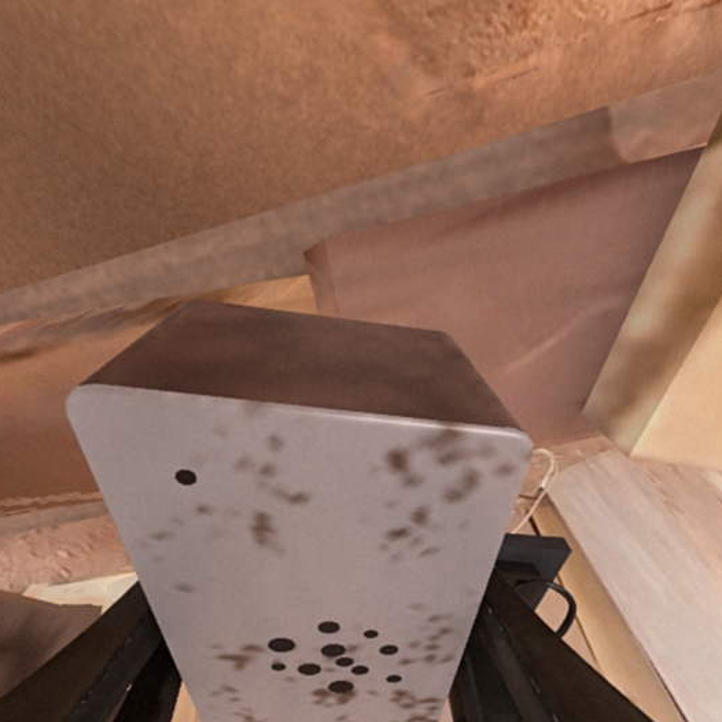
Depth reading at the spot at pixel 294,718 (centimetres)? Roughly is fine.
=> 8
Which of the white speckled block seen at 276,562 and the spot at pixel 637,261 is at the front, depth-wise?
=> white speckled block seen at 276,562
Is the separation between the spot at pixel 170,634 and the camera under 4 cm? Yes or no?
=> No
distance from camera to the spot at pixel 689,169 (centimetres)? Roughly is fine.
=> 14
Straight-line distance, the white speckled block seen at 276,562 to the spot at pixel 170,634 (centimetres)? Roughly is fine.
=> 3
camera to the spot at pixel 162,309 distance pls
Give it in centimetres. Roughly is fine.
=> 18
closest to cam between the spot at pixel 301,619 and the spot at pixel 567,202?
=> spot at pixel 301,619
